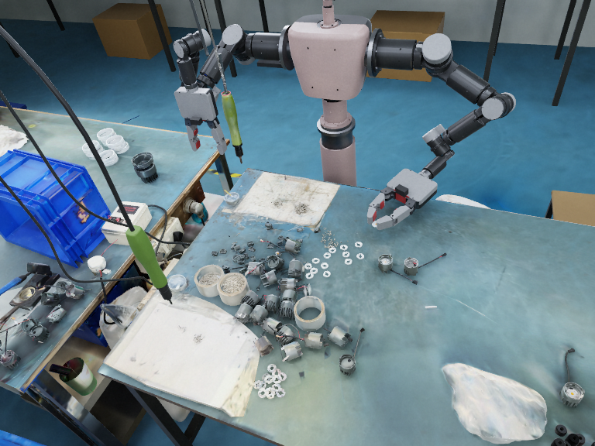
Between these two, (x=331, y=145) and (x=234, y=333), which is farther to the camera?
(x=331, y=145)

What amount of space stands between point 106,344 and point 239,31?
4.424ft

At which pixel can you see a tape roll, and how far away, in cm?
(225, 297), 142.6 cm

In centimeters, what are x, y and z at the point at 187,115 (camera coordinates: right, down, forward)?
(-42.0, -41.1, 174.0)

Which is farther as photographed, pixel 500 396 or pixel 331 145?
pixel 331 145

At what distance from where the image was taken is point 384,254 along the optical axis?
4.815 ft

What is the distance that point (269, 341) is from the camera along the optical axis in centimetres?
130.7

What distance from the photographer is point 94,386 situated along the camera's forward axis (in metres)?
1.664

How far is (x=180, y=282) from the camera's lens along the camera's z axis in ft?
5.014

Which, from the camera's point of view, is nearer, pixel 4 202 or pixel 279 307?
pixel 279 307

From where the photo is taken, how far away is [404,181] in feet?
5.280

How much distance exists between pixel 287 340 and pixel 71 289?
791mm

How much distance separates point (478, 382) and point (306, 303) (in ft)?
1.701

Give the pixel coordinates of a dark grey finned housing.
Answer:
(146, 159)

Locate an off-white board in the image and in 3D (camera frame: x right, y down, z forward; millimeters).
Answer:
(259, 207), at (-146, -62, 1760)

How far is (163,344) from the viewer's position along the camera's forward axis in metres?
1.361

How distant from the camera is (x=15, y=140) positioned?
2.314 metres

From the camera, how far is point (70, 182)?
1.548 metres

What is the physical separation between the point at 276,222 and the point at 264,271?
9.41 inches

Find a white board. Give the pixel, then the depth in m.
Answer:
(220, 365), 1.290 m

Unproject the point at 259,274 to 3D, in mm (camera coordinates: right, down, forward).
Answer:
(-127, 170, 1500)
